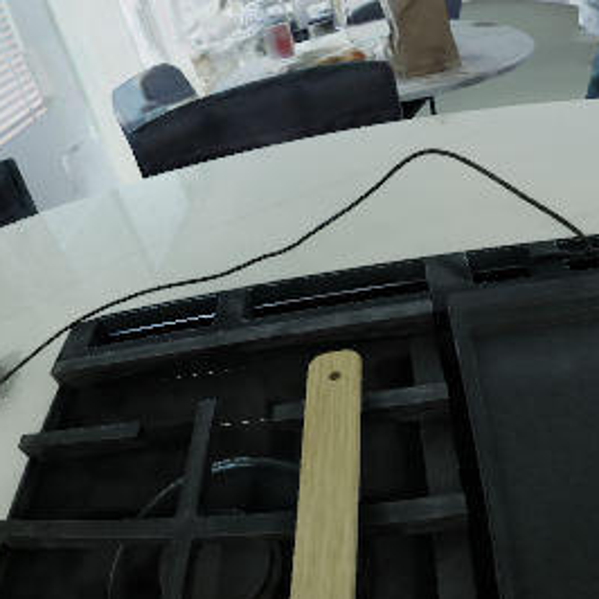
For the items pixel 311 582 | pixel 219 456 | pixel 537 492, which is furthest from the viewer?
pixel 219 456

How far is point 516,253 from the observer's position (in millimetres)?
318

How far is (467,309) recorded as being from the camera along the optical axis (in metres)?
0.275

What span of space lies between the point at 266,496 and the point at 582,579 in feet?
0.530

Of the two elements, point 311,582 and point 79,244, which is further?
point 79,244

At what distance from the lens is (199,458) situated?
24.4cm

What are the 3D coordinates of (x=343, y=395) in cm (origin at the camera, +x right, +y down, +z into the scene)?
(1.9, 4.2, 23.2)

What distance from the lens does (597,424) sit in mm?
203

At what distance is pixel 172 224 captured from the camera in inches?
20.79

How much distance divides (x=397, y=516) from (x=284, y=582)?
70 mm

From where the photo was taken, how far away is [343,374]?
0.793 ft

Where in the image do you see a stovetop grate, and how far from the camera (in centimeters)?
[453, 519], 19.0 centimeters

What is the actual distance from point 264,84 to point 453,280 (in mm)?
583

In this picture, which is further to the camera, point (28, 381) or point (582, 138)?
point (582, 138)

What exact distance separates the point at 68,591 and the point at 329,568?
18.5 centimetres

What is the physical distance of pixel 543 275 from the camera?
0.288 m

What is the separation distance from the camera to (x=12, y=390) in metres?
0.387

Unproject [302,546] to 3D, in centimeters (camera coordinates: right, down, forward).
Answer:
(0.0, 8.9, 17.7)
